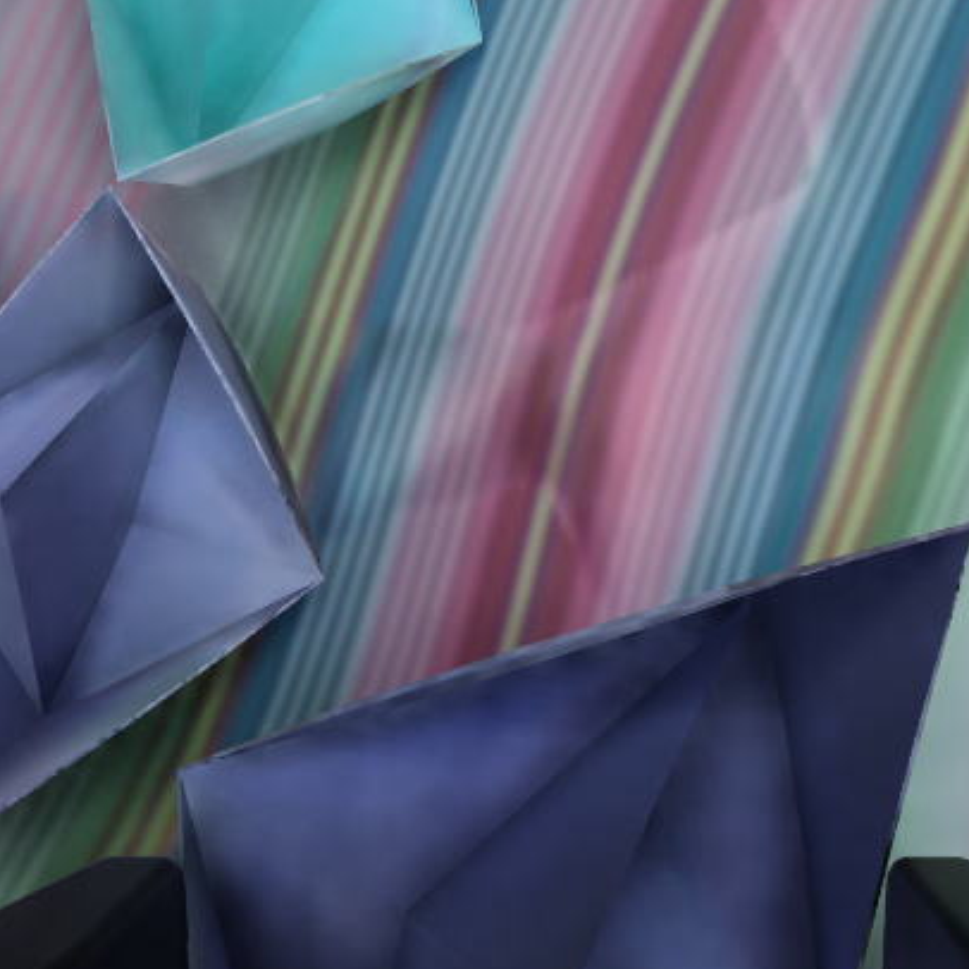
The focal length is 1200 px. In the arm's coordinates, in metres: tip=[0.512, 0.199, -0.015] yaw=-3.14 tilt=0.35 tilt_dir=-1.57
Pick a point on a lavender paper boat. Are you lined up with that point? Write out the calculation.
Lavender paper boat: at (99, 557)
Going straight down, the gripper lands at: (549, 808)
Offset right in the picture ~ -0.048 m
Offset up in the picture ~ 0.027 m
Picture right, in the arm's axes = (cos(yaw), sin(yaw)) = (cos(-3.14), sin(-3.14)) = (-1.000, -0.002)
Picture up, in the arm's axes = (-sin(yaw), cos(yaw)) = (0.002, -1.000)
Move = offset right * picture right + offset up * picture up = -0.048 * (-1.000, -0.002) + 0.027 * (0.002, -1.000) = (0.048, -0.027) m
Goal = tip + move = (0.512, 0.199) + (0.048, -0.027) = (0.560, 0.172) m
Length of the move = sqrt(0.048**2 + (-0.027)**2) = 0.055 m
Lined up (within 0.02 m)? 0.055 >= 0.02, so no
